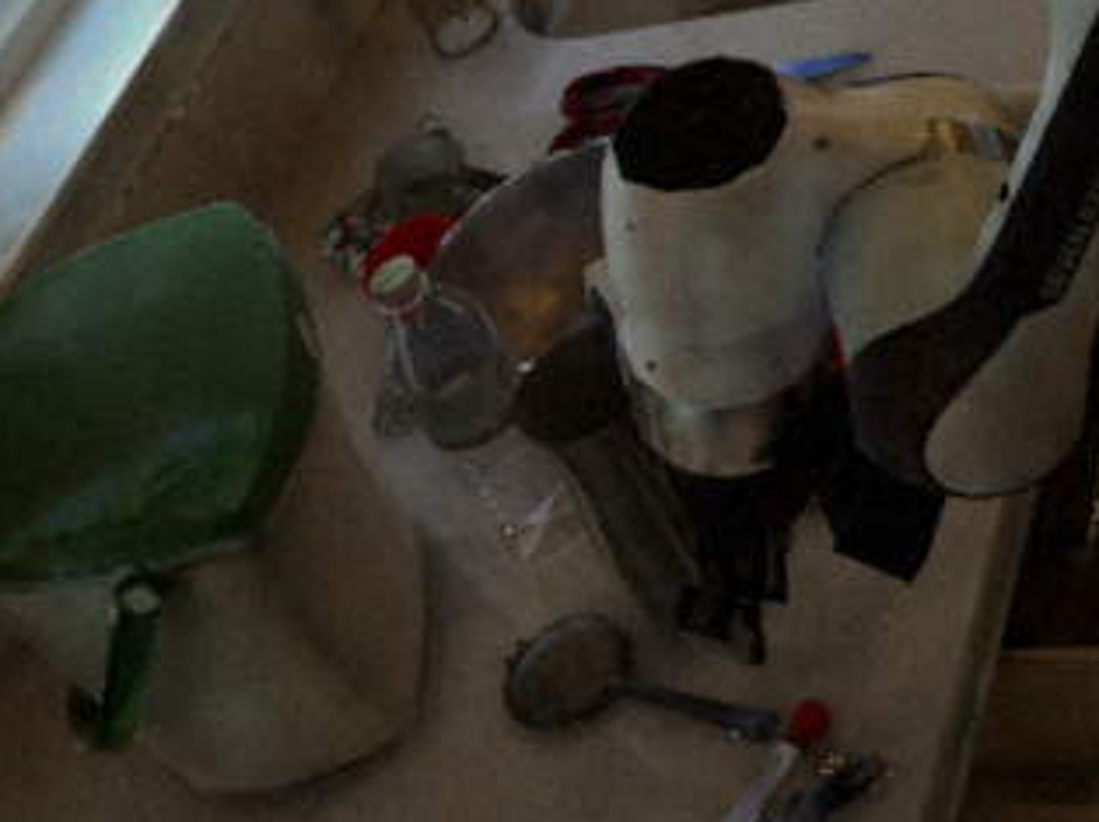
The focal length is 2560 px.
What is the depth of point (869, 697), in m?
1.239
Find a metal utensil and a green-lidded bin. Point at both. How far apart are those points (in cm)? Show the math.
Metal utensil: pixel (568, 694), depth ~ 130.8 cm
Green-lidded bin: pixel (246, 596), depth ~ 125.2 cm
Difference across the image ~ 16.8 cm
Depth difference = 130.8 - 125.2 = 5.6 cm
Total distance = sqrt(difference across the image**2 + depth difference**2) = sqrt(16.8**2 + 5.6**2) = 17.7 cm
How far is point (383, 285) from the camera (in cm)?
131.5
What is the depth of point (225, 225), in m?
1.399
